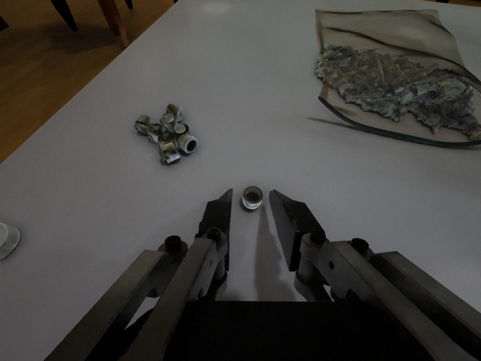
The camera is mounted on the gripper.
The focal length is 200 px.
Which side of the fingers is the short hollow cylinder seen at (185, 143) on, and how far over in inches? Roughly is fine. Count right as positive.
-2
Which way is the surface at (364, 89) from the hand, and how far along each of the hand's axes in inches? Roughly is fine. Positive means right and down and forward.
(5, -3, 4)
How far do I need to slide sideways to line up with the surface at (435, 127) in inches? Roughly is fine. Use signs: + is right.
7
